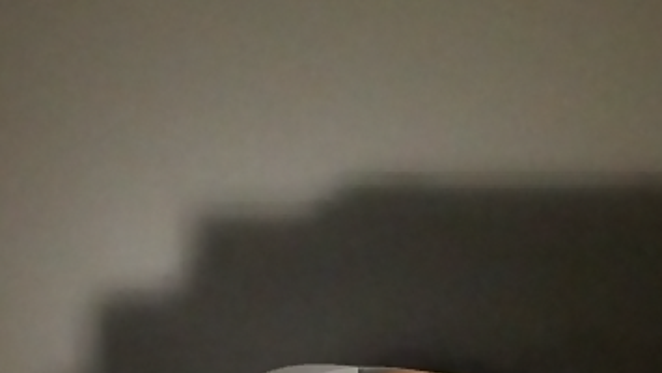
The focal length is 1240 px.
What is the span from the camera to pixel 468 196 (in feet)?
0.42

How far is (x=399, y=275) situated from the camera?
0.13 meters

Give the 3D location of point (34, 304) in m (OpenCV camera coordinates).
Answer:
(-0.031, 0.012, 0.130)

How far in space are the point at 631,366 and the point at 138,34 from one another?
62 mm

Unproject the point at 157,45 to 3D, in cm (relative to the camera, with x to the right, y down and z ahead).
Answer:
(-1.8, -1.5, 13.2)

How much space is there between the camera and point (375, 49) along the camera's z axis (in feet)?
0.43

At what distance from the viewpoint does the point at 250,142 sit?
0.427 feet

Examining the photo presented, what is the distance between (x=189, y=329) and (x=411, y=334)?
0.02m

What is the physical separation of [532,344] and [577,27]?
0.03m

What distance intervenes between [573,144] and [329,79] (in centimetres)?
2.6

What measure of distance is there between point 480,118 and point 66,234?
0.04 m

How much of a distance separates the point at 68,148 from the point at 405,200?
1.40 inches

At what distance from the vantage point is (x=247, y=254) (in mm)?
129

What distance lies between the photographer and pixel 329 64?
0.428 ft

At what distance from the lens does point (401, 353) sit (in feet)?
0.42

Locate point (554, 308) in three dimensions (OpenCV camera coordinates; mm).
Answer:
(23, 13, 127)

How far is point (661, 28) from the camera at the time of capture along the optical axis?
0.424 ft

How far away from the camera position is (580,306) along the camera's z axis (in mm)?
127
